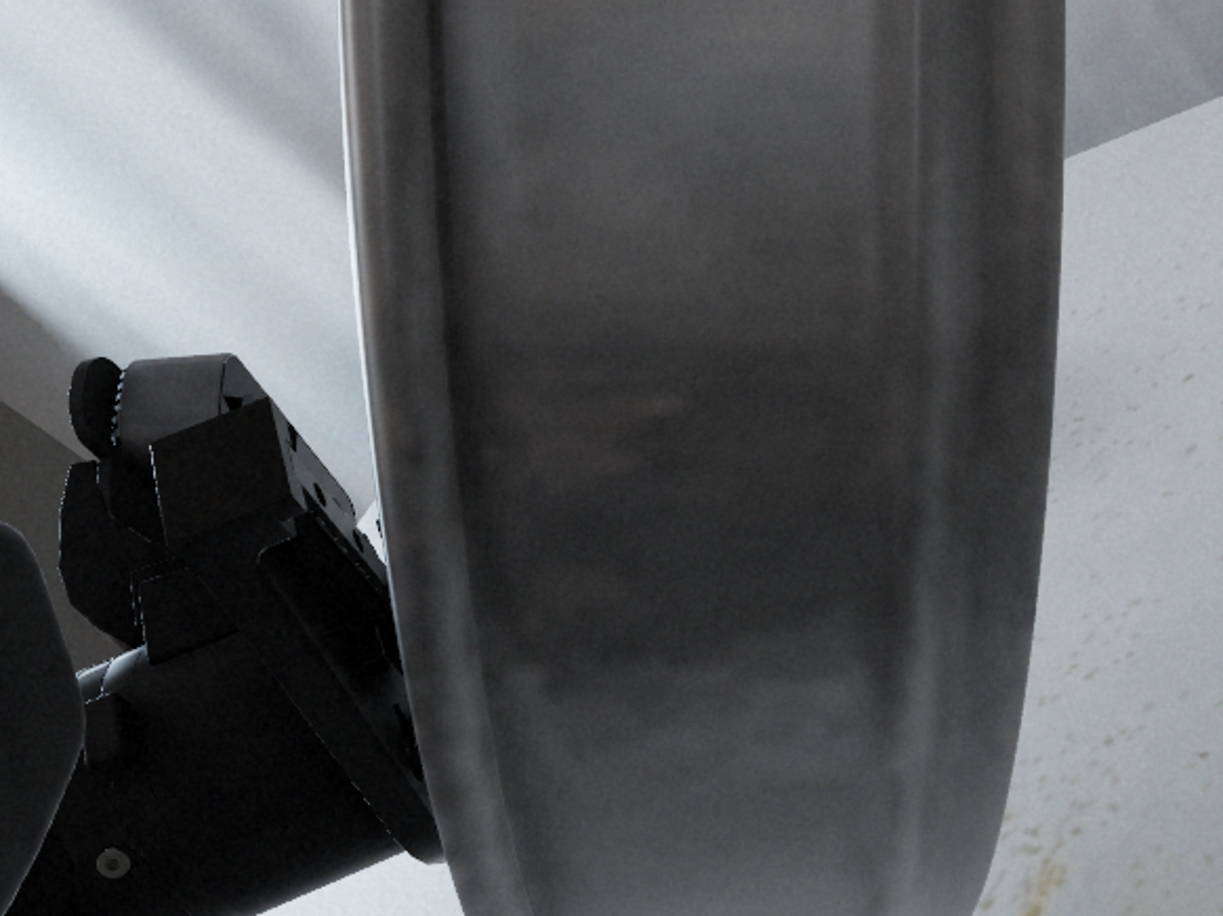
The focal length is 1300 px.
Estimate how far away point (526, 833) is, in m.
0.110
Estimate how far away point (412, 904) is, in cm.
61.4
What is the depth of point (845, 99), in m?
0.087
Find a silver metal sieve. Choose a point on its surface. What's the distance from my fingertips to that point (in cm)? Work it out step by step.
Where the fingertips would meet: at (711, 626), depth ~ 9.8 cm
Silver metal sieve: at (581, 433), depth ~ 9.1 cm
Forward = object depth - fingertip depth = 9.1 - 9.8 = -0.7 cm
Right of the fingertips ~ -0.9 cm
Down from the fingertips ~ -1.4 cm
Total distance = sqrt(forward**2 + right**2 + down**2) = sqrt((-0.7)**2 + (-0.9)**2 + (-1.4)**2) = 1.8 cm
